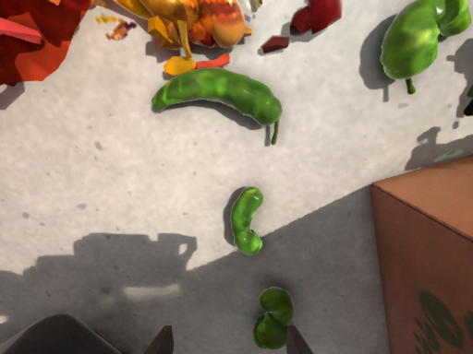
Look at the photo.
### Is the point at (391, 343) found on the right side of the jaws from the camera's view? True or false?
True.

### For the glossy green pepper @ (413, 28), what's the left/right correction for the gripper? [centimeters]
12.3 centimeters right.

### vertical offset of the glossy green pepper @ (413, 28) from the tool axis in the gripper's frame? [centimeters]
15.4 centimeters up.

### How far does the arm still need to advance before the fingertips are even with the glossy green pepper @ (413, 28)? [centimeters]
Approx. 9.0 centimeters.

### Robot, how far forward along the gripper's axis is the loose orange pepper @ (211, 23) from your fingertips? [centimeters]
Approx. 9.6 centimeters.

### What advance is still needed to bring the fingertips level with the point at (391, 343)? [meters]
Approx. 0.108 meters.

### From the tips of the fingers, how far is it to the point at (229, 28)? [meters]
Approx. 0.181 meters.

